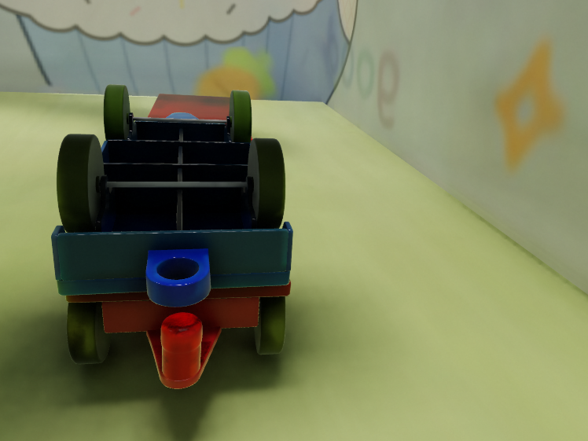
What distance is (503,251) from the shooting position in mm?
309

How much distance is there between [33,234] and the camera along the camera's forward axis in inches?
11.29

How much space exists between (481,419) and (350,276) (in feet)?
0.340

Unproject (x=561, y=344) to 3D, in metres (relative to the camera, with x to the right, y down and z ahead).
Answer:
(0.122, 0.057, 0.225)

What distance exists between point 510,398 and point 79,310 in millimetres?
163

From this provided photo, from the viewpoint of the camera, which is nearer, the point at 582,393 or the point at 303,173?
the point at 582,393

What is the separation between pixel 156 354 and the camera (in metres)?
0.163

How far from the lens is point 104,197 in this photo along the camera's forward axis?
0.569 feet

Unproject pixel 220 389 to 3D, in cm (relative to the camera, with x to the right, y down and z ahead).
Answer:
(-2.7, 6.2, 18.7)

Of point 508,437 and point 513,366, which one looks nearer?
point 508,437

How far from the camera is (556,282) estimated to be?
0.277 metres

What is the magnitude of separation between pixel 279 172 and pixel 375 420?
0.094m

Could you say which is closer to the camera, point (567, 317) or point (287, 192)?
point (567, 317)

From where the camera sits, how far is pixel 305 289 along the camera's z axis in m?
0.253

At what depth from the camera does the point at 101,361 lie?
18.8cm

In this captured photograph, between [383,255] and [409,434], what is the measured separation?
13.1 centimetres

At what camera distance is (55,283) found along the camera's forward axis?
0.798 feet

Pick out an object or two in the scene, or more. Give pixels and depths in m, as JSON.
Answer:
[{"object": "blue toy carriage", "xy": [197, 219], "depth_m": 0.201}]
